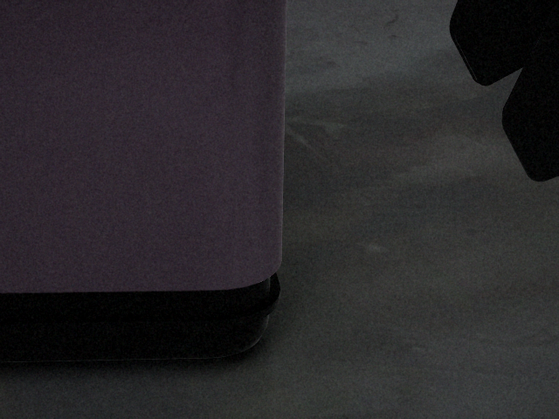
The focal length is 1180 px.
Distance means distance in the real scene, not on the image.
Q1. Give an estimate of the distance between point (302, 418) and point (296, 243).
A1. about 8.0 centimeters

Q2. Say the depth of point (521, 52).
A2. about 18.1 centimeters

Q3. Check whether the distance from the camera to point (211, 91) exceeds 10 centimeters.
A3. yes

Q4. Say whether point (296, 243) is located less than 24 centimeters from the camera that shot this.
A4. no

